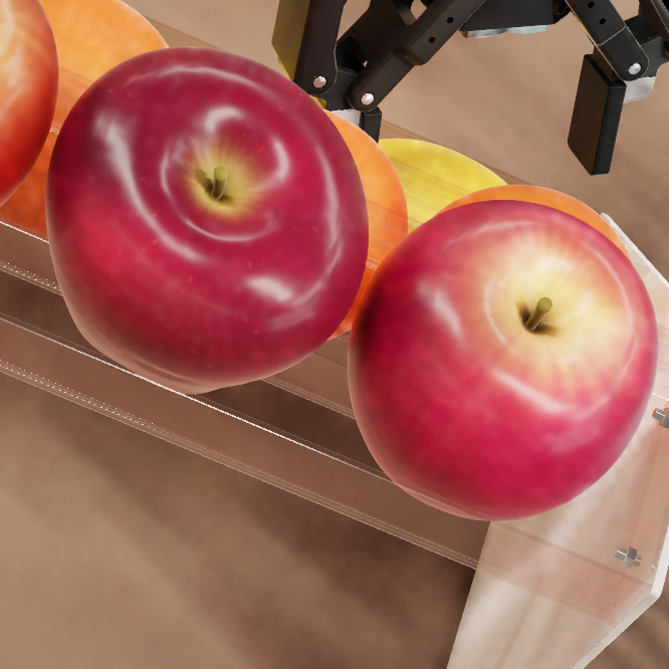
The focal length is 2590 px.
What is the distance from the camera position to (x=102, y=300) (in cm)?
62.6

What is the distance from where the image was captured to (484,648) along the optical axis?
2.733 feet

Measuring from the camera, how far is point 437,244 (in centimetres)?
64.2

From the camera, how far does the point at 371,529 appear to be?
89.7 cm

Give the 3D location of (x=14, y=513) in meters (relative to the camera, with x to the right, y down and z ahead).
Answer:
(-0.106, 0.059, 0.862)

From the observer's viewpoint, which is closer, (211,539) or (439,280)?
(439,280)

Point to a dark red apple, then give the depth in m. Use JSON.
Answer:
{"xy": [179, 185], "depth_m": 0.622}

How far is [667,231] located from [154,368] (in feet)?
1.28

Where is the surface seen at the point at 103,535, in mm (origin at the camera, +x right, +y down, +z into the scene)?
(-77, 67, 868)

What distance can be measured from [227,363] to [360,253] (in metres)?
0.04

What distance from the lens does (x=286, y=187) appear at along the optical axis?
2.057 ft

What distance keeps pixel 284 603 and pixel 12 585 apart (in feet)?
0.30

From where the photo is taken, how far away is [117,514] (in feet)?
2.86

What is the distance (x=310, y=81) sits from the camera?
834mm

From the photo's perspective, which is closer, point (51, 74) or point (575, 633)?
point (51, 74)

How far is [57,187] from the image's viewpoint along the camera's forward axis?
628 millimetres

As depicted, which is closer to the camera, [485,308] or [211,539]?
[485,308]

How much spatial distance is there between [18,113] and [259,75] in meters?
0.06
